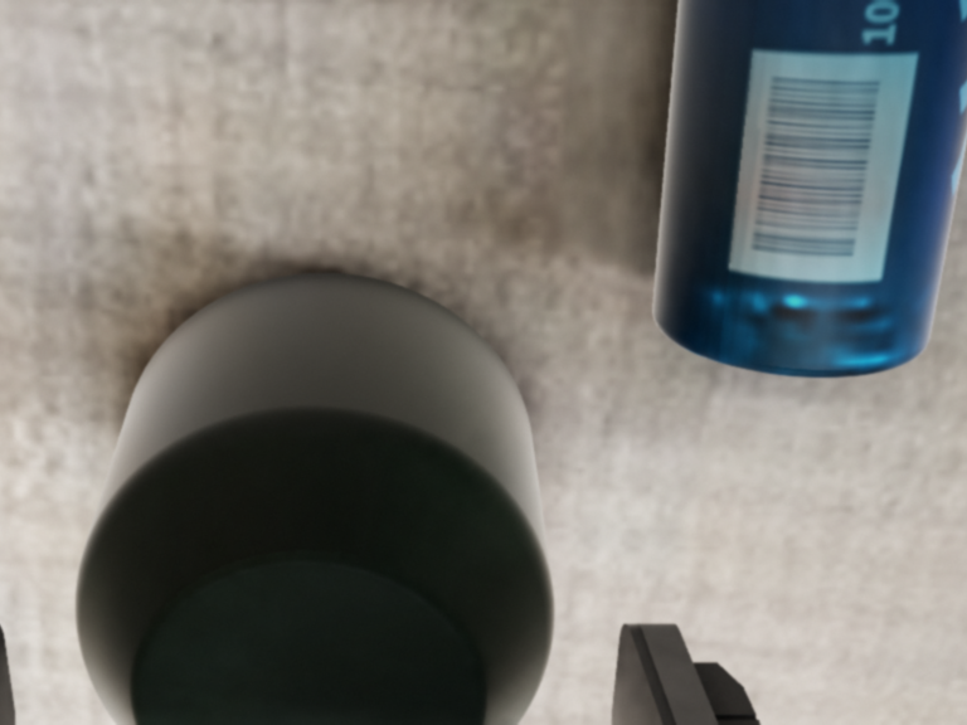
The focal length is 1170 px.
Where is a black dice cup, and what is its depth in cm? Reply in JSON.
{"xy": [348, 573], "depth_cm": 14.9}
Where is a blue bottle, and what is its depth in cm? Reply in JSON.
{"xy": [749, 271], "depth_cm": 16.3}
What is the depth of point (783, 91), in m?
0.15
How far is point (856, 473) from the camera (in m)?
0.22
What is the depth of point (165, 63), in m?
0.19
